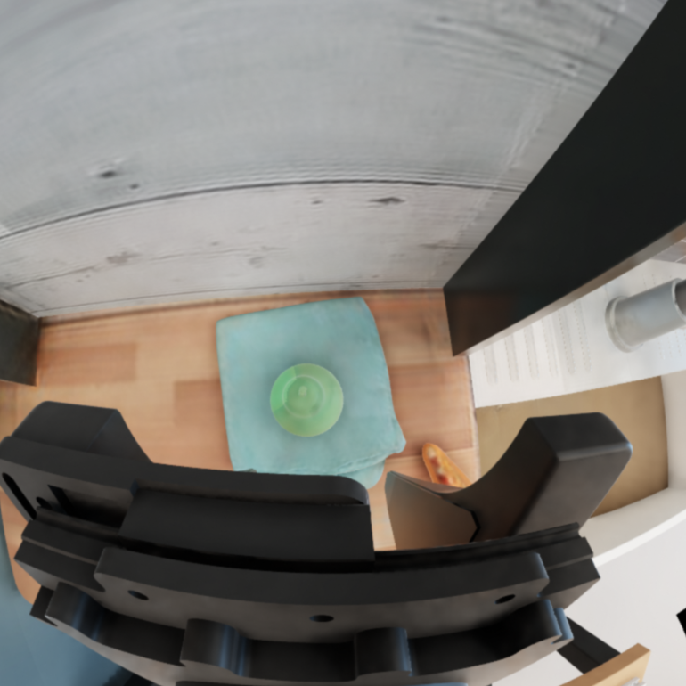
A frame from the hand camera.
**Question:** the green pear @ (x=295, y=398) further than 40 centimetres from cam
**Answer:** no

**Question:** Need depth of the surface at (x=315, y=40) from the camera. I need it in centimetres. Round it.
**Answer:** 7 centimetres, roughly.

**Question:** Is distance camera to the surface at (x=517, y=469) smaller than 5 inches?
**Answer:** yes

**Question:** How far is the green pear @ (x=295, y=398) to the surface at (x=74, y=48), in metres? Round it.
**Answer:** I'd say 0.16 metres.

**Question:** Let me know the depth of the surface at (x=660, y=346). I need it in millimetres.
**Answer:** 251 millimetres or so.

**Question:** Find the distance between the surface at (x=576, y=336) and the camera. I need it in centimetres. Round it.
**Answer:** About 25 centimetres.

